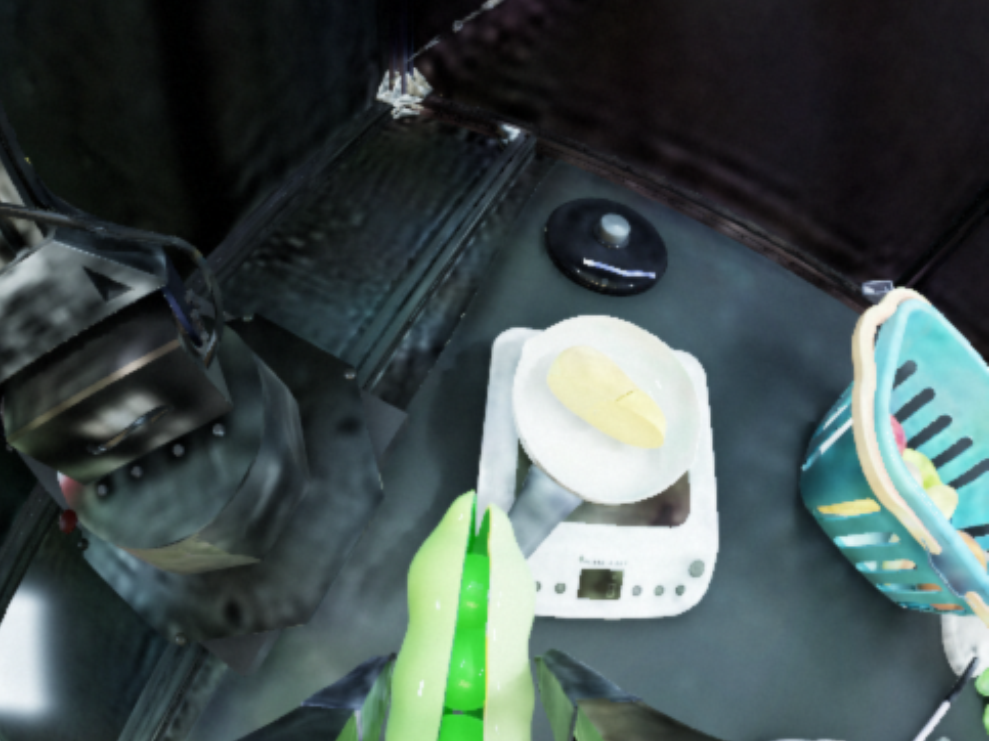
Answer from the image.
**Could you estimate how far the black round lid seen at (x=611, y=260) is from the fingertips of the gripper?**
0.347 m

**Ignoring left-right and up-down, how far ahead of the fingers along the gripper's pointing direction is the teal basket seen at (x=869, y=404)?**
0.116 m

**Need the left-right offset of the teal basket seen at (x=869, y=404) wrt the fingertips.**
right by 0.230 m

